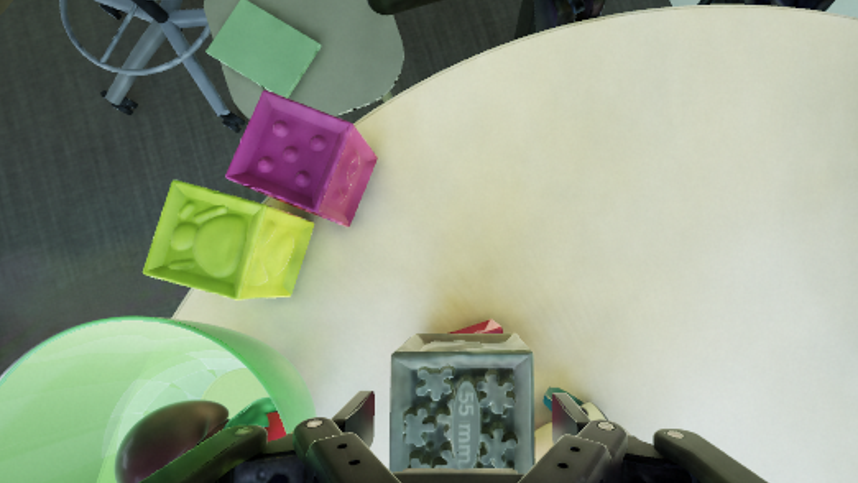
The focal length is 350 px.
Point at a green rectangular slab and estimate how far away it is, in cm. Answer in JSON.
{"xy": [260, 61], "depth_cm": 89.2}
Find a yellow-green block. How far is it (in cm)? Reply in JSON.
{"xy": [206, 222], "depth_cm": 19.3}
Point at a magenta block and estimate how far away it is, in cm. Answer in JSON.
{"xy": [308, 145], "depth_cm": 19.7}
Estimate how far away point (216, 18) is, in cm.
91.2
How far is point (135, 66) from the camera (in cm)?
121.2
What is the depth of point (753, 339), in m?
0.241
